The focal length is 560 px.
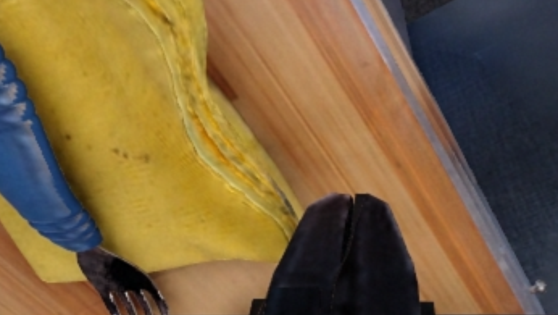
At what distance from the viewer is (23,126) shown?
17.0cm

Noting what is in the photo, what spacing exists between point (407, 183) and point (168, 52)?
9.7 centimetres

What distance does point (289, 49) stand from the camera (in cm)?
17.4

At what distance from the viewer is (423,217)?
20.3 cm

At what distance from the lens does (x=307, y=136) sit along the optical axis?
0.624 ft

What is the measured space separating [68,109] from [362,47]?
0.302ft

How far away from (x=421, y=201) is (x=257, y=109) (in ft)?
0.223

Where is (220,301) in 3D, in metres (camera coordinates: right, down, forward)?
(-0.024, 0.060, 0.238)

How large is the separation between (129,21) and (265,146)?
7.3cm

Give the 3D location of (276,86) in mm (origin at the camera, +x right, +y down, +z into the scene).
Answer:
(0, -23, 182)

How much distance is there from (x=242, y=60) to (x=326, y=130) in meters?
0.035

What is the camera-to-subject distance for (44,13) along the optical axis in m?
0.168

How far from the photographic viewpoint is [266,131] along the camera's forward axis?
0.191 metres

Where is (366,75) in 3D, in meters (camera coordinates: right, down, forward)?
(0.028, -0.026, 0.175)

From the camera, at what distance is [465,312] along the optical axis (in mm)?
228

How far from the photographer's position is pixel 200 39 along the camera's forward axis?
0.474 ft

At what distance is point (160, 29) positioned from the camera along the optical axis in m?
0.136

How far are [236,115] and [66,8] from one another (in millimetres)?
54
